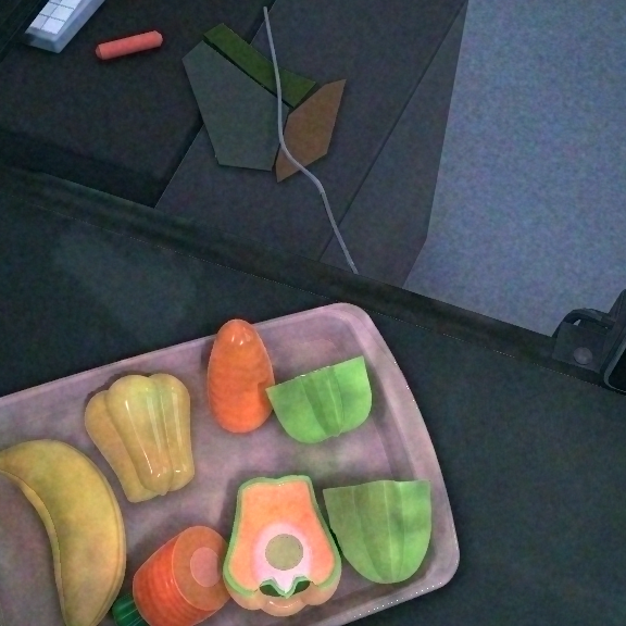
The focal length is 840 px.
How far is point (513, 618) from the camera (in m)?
0.368
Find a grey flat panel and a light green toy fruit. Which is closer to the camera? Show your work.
Grey flat panel: at (238, 104), depth ≈ 83.6 cm
Light green toy fruit: at (335, 408), depth ≈ 36.9 cm
Depths: 36.9 < 83.6
Closer: light green toy fruit
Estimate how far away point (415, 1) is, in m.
0.911
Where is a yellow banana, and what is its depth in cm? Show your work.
Location: (76, 526)
Edge pixels: (26, 442), (113, 601)
Size in the image = sqrt((113 - 26)^2 + (601 - 442)^2) = 181 px
Actual size ≈ 8.1 cm
Depth = focal length * actual size / size in the image = 840 * 8.1 / 181 = 37.6 cm
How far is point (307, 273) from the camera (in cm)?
45.2
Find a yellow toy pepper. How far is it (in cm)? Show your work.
Location: (140, 429)
Edge pixels: (135, 375), (143, 500)
Size in the image = sqrt((143 - 135)^2 + (500 - 375)^2) = 125 px
Actual size ≈ 5.8 cm
Depth = focal length * actual size / size in the image = 840 * 5.8 / 125 = 39.0 cm
